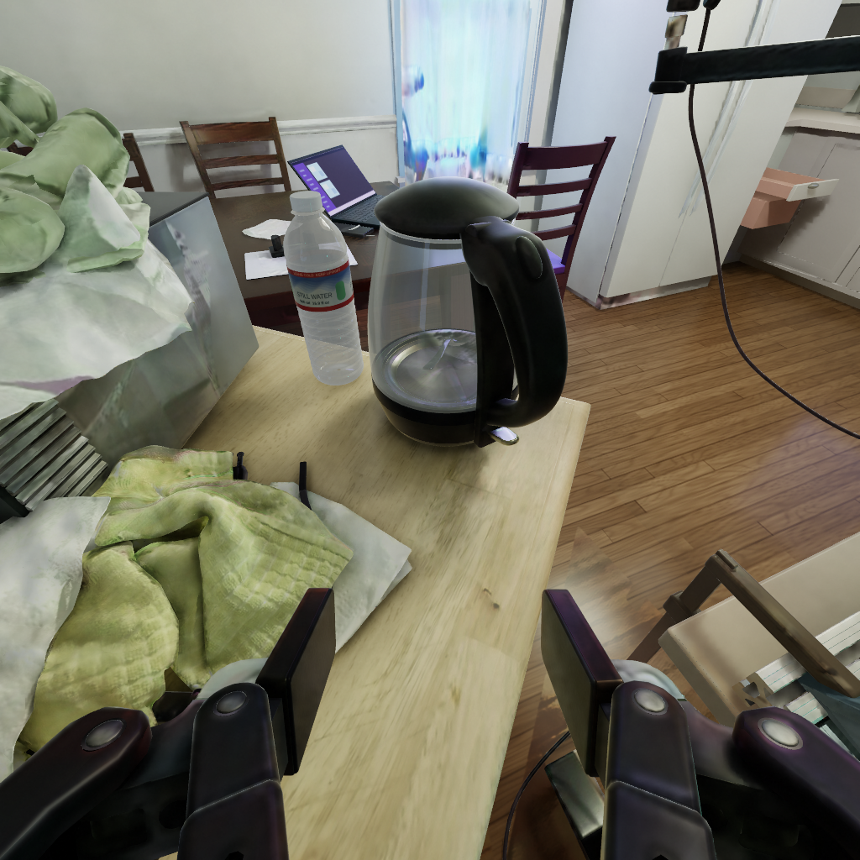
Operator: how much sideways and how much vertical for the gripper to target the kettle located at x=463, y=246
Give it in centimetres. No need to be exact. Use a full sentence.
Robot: Before approaching the kettle located at x=463, y=246, the arm must first move 2 cm to the right and 15 cm up.
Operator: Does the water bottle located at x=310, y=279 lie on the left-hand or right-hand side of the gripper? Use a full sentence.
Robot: For alignment with the water bottle located at x=310, y=279, the direction of travel is left.
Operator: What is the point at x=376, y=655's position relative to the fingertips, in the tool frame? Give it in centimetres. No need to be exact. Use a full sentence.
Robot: Getting the fingertips onto the point at x=376, y=655 requires moving 4 cm to the left, 12 cm down and 14 cm forward.
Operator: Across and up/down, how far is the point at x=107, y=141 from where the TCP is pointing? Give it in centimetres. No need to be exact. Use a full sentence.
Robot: Lining up the fingers on the point at x=107, y=141 means moving them 24 cm to the left and 23 cm up.
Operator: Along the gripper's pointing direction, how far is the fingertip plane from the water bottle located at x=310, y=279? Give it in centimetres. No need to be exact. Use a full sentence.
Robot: The forward offset of the water bottle located at x=310, y=279 from the gripper's fingertips along the tool axis is 31 cm.
